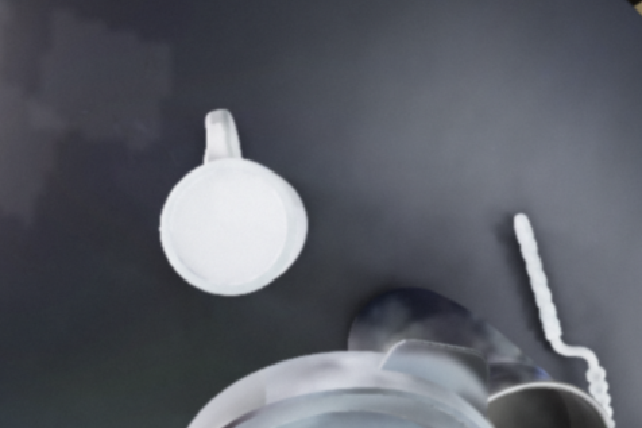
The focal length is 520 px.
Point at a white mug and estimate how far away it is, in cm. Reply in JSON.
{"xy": [228, 251], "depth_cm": 27.0}
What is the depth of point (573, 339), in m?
0.403
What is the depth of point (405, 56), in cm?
37.9
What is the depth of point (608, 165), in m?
0.388
